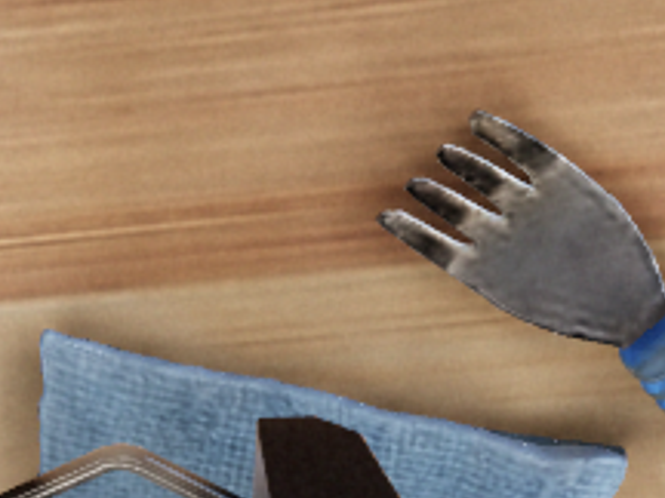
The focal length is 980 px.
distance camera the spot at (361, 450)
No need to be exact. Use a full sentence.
Measured from the camera, the spot at (361, 450) is 11 centimeters away.

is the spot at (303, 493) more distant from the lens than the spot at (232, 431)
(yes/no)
No.

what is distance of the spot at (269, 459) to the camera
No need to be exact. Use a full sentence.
The camera's distance to the spot at (269, 459) comes out to 10 centimeters.

